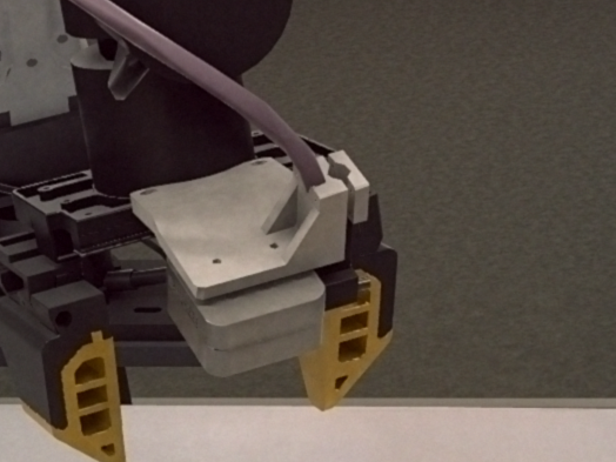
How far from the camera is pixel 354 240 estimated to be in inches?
35.57

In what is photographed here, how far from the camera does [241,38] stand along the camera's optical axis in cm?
80.0

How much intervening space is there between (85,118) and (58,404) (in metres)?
0.098

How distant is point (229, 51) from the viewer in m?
0.800

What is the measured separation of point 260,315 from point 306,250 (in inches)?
1.02

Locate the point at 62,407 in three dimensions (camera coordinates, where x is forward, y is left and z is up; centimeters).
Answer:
(88.7, 8.3, -6.0)

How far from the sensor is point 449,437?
3.978ft

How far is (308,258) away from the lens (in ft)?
2.729

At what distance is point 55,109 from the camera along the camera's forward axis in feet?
4.144

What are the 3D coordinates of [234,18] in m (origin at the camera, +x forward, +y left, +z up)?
(0.798, 0.022, 0.065)

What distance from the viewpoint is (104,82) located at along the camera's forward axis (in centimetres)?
87.5

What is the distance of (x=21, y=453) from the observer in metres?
1.252

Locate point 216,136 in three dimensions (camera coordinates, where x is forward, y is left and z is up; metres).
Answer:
(0.882, 0.031, 0.032)

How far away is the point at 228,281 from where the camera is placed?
82.3cm

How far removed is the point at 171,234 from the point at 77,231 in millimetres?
45
